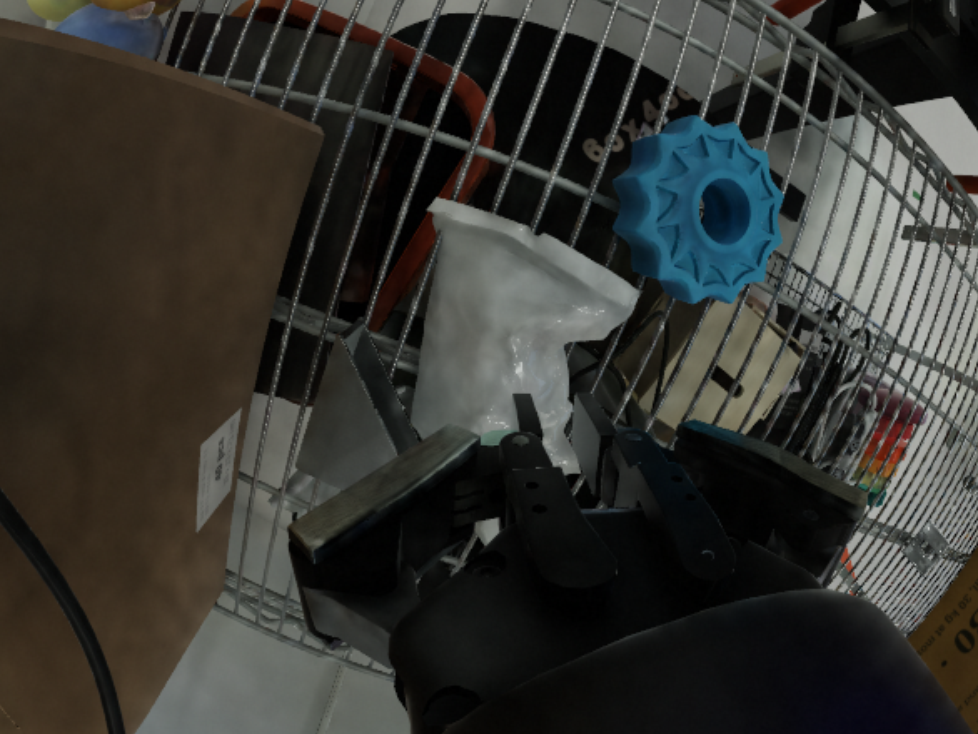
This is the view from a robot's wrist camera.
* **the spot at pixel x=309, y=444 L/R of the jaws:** Left.
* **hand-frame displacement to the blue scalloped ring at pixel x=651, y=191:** 4.1 centimeters right, 8.5 centimeters up, 2.1 centimeters forward.
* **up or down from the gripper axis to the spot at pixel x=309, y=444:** Down.
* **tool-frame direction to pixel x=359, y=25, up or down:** Up.
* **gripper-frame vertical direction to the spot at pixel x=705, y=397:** Down.
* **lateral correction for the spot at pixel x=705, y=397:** Right.
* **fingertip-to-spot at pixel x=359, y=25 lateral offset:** 11.8 centimeters left.
